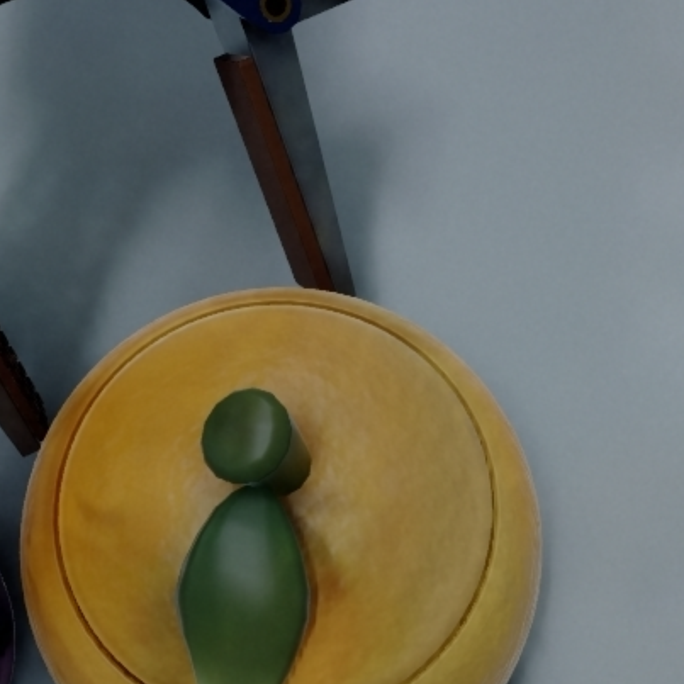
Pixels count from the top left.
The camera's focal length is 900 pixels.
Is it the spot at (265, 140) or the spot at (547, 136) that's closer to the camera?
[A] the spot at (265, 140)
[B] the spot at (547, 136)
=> A
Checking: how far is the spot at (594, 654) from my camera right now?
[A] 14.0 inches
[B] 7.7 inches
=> B
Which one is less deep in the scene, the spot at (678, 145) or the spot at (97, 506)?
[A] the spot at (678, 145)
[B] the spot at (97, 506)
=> B
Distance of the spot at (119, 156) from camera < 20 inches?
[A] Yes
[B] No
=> A
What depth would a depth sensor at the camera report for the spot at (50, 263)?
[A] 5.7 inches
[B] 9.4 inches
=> B
